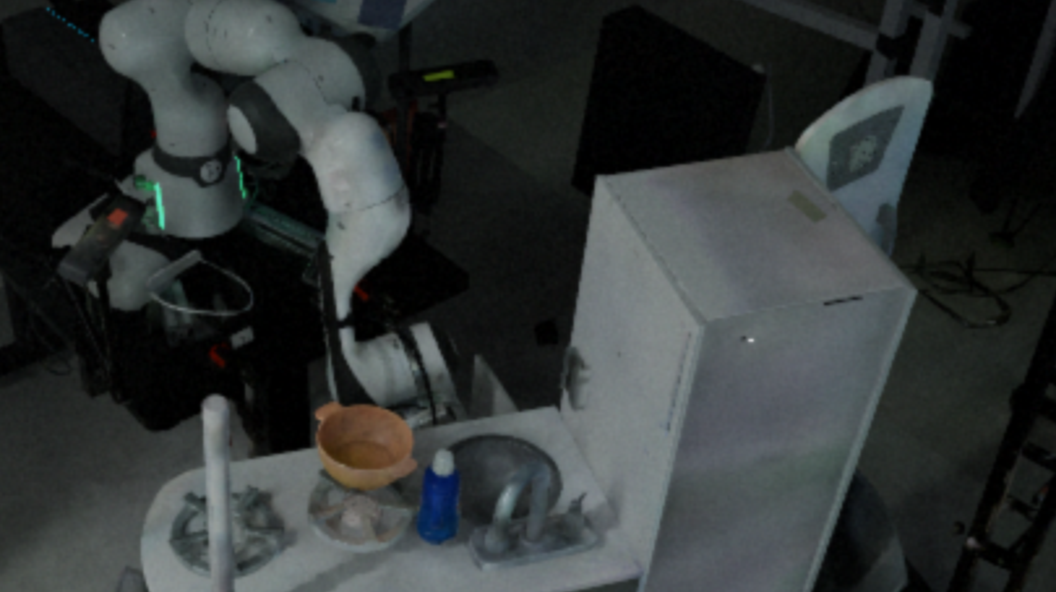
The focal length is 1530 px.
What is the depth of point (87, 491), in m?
3.130
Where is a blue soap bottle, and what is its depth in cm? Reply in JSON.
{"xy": [434, 507], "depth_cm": 180.0}
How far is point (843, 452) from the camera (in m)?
1.819
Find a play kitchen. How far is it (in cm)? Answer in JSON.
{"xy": [697, 285], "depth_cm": 164.2}
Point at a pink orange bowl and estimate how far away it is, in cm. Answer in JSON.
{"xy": [366, 460], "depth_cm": 191.2}
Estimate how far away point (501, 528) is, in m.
1.734
